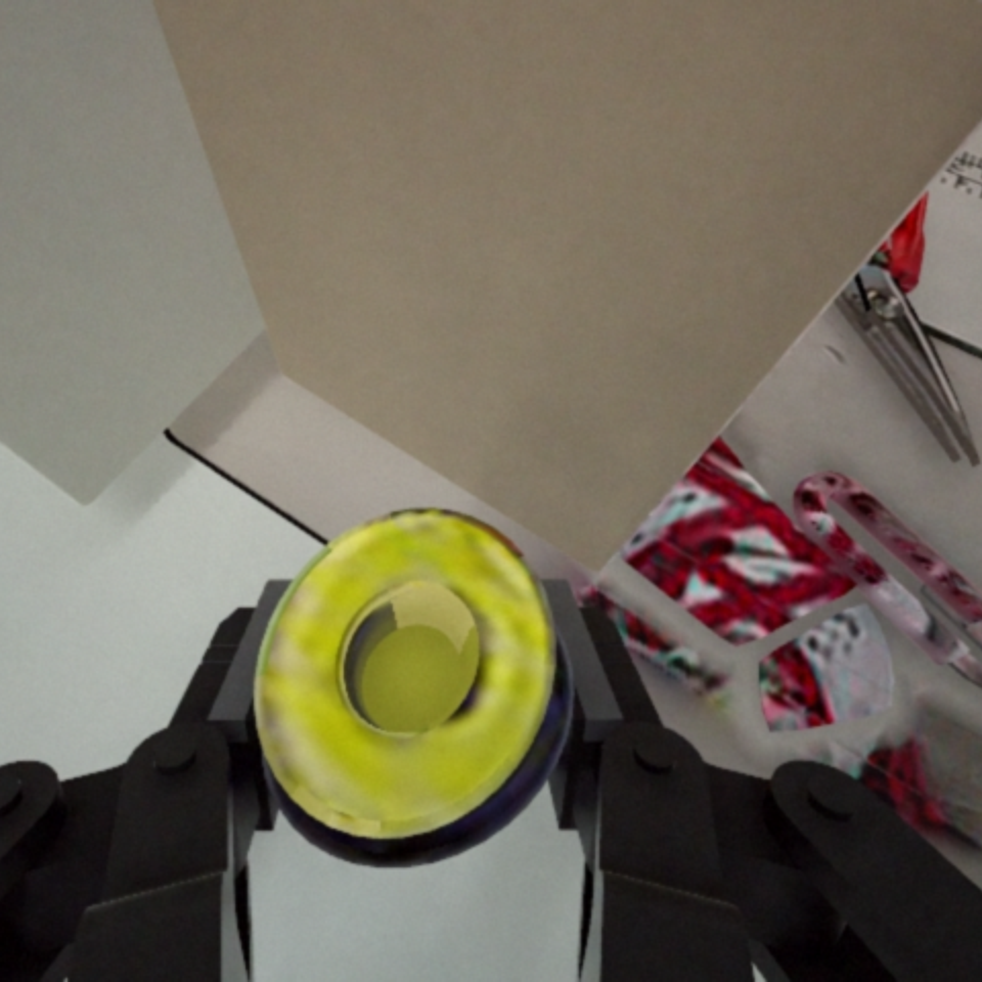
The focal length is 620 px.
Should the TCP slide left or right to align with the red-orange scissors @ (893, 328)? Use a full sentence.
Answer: The red-orange scissors @ (893, 328) is positioned to the gripper's right.
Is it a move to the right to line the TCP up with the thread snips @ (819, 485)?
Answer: yes
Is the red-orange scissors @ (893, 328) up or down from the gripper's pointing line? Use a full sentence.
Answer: For pointing at the red-orange scissors @ (893, 328), the required vertical shift in the end effector's frame is up.
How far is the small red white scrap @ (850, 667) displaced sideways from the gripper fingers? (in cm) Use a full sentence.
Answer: With respect to the gripper tips, the lateral displacement of the small red white scrap @ (850, 667) is 11.9 cm to the right.
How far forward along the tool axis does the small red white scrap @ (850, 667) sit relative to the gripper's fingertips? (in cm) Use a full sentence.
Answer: Along where the gripper points, the separation between its tips and the small red white scrap @ (850, 667) is 4.1 cm.
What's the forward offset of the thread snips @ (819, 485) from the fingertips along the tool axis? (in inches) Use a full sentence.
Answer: The forward offset of the thread snips @ (819, 485) from the gripper's fingertips along the gripper's pointing direction is 2.9 in.
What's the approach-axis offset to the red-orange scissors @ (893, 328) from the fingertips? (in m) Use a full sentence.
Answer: The along-axis distance from the fingertips to the red-orange scissors @ (893, 328) works out to 0.119 m.
